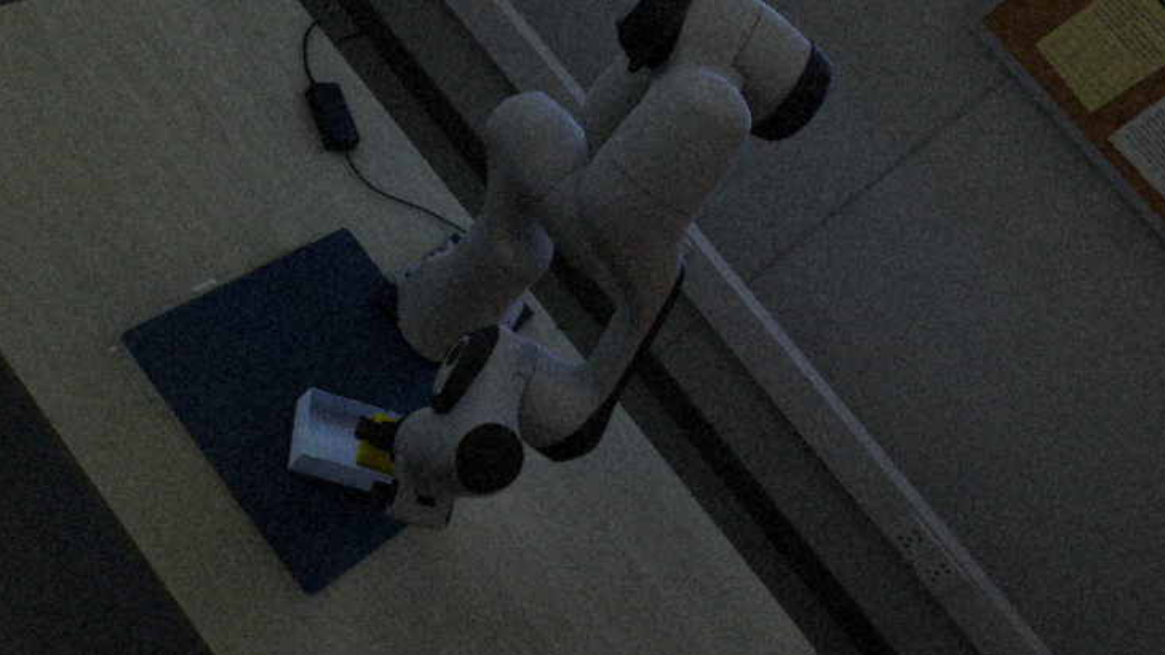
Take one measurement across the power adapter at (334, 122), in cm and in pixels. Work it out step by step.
Actual span ≈ 11.5 cm
Endpoints: (318, 81), (345, 149)
Span in the image = √((345 − 318)² + (149 − 81)²) = 73 px
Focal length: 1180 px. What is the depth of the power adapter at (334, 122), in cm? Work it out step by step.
Depth = focal length × actual span / span in the image = 1180 × 11.5 / 73 = 185.9 cm
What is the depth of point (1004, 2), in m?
2.017
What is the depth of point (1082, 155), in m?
2.042
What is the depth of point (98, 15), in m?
1.691
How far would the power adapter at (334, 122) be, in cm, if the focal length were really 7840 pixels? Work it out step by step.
Depth = focal length × actual span / span in the image = 7840 × 11.5 / 73 = 1235.1 cm
